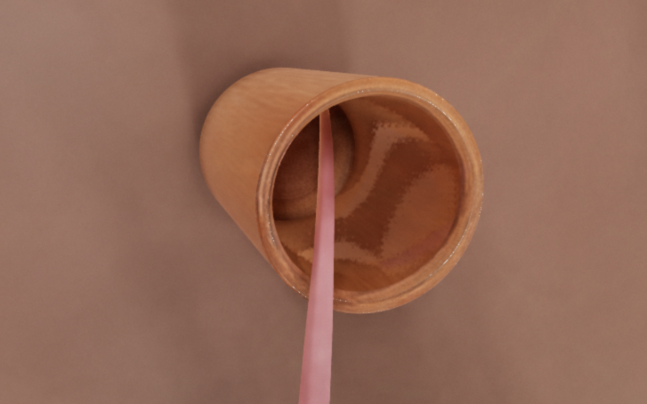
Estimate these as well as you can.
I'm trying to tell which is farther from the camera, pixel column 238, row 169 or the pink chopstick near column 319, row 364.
pixel column 238, row 169

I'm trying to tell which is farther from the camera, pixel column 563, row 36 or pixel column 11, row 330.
pixel column 563, row 36

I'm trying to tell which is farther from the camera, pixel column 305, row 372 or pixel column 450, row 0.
pixel column 450, row 0

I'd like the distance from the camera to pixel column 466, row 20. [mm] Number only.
355

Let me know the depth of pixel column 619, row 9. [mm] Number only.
386

